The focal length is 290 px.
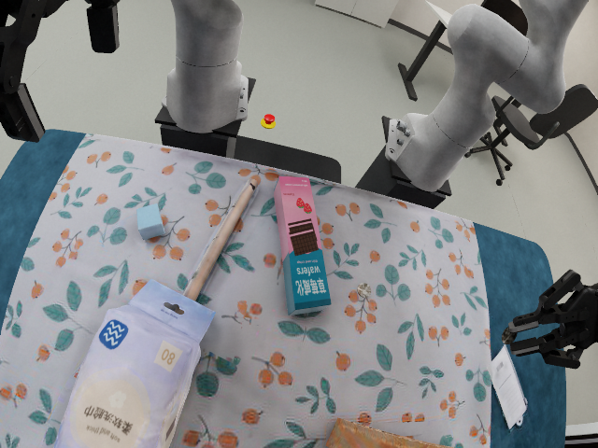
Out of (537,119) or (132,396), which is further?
(537,119)

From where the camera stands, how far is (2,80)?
0.219ft

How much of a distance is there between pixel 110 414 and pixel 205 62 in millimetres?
488

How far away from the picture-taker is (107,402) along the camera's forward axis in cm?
20.9

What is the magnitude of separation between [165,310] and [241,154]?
3.268ft

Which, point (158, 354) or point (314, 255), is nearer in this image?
point (158, 354)

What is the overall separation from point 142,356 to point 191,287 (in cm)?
12.9

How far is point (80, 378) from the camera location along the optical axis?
0.21 m

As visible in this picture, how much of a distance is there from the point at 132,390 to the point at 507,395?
0.65 metres

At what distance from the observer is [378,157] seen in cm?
71.3

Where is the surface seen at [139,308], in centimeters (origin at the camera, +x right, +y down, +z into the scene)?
(-19.7, 10.5, 31.3)

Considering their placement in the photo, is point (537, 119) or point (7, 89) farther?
point (537, 119)

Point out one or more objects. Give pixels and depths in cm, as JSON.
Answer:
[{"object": "purple tissue pack", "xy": [120, 380], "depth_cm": 22.6}, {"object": "wooden rolling pin", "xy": [206, 263], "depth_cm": 38.7}, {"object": "light blue cube block", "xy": [147, 217], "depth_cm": 37.5}, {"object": "white flat pouch", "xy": [515, 401], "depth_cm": 41.2}]

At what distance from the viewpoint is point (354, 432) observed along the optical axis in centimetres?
28.6

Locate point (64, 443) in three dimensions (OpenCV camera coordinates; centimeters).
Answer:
(-24.6, 23.1, 17.0)

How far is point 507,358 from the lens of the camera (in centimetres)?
45.8

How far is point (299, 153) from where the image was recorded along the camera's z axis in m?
1.32

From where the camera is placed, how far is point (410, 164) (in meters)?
0.59
